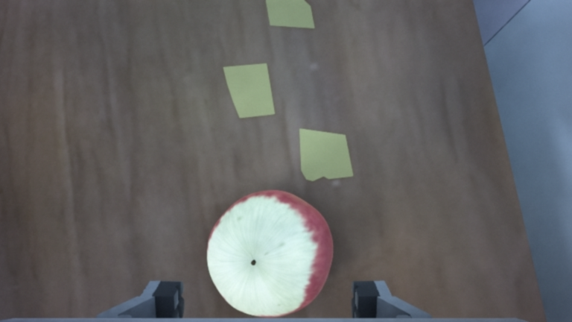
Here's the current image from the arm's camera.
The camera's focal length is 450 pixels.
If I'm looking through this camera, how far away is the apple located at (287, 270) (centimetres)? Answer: About 24.0 centimetres from the camera.
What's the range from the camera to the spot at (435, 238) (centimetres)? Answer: The spot at (435, 238) sits about 30.9 centimetres away.
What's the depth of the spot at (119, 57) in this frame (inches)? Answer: 13.1 inches, roughly.
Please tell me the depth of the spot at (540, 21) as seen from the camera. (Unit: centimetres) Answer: Approximately 36.8 centimetres.
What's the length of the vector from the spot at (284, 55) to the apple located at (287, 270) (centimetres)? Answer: I get 16.4 centimetres.
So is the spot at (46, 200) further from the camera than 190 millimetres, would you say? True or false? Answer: true
